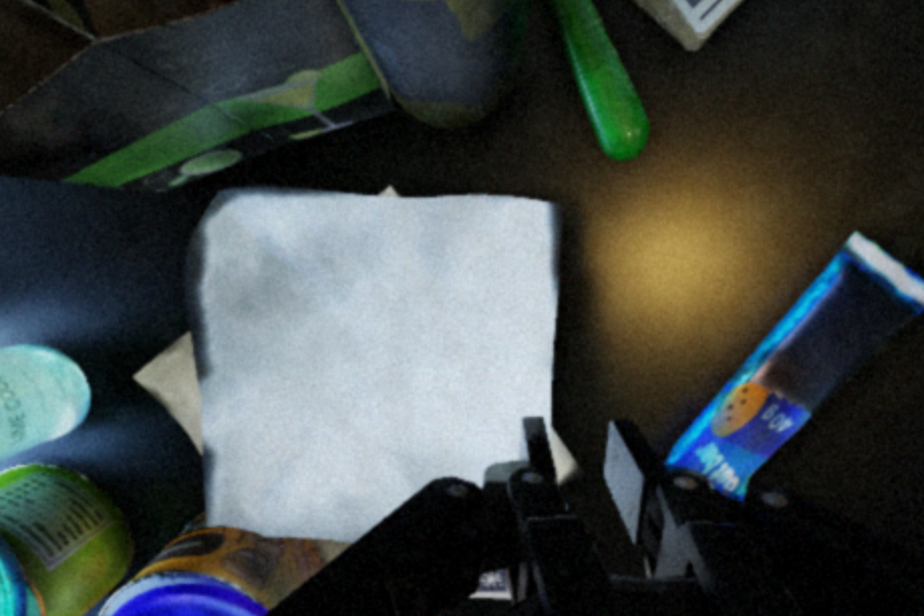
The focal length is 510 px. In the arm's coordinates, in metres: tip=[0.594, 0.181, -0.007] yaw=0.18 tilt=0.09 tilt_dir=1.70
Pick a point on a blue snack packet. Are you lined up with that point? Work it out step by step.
Blue snack packet: pixel (830, 343)
Spot straight below the gripper: (545, 389)
Gap right in the image ≈ 0.128 m
Gap up in the image ≈ 0.024 m
Image right, in the arm's axes = (cos(yaw), sin(yaw)) = (cos(0.18), sin(0.18)) = (0.984, 0.179)
Image up, in the arm's axes = (-sin(yaw), cos(yaw)) = (-0.179, 0.984)
Move = gap right × image right + gap up × image up = 0.128 × (0.984, 0.179) + 0.024 × (-0.179, 0.984) = (0.122, 0.047) m
Target = tip + move = (0.594, 0.181) + (0.122, 0.047) = (0.716, 0.228) m
Distance to move = √(0.122² + 0.047²) = 0.131 m
Lined up (within 0.02 m)? 0.131 ≥ 0.02, so no
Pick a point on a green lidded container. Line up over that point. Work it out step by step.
Green lidded container: pixel (75, 522)
Spot straight below the gripper: (545, 389)
Gap right in the image ≈ -0.227 m
Gap up in the image ≈ -0.070 m
Image right, in the arm's axes = (cos(yaw), sin(yaw)) = (cos(0.18), sin(0.18)) = (0.984, 0.179)
Image up, in the arm's axes = (-sin(yaw), cos(yaw)) = (-0.179, 0.984)
Move = gap right × image right + gap up × image up = -0.227 × (0.984, 0.179) + (-0.070) × (-0.179, 0.984) = (-0.211, -0.110) m
Target = tip + move = (0.594, 0.181) + (-0.211, -0.110) = (0.383, 0.071) m
Distance to move = √((-0.211)² + (-0.110)²) = 0.238 m
Lined up already (within 0.02 m)? 0.238 ≥ 0.02, so no
